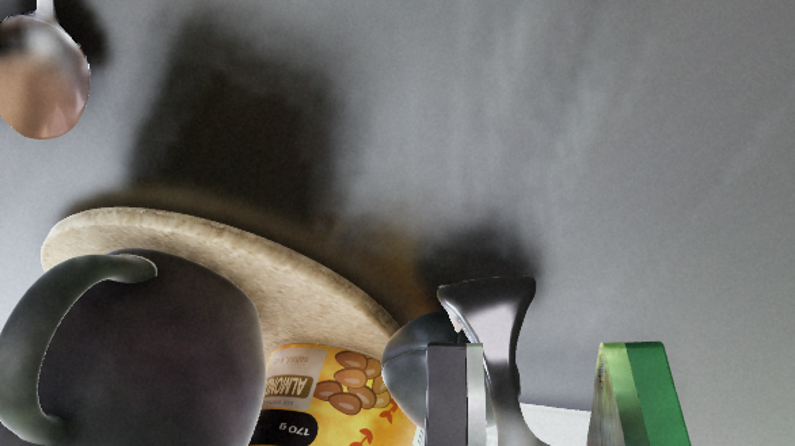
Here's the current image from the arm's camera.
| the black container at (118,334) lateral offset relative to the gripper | Left: 0.132 meters |
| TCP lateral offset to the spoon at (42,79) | Left: 0.143 meters |
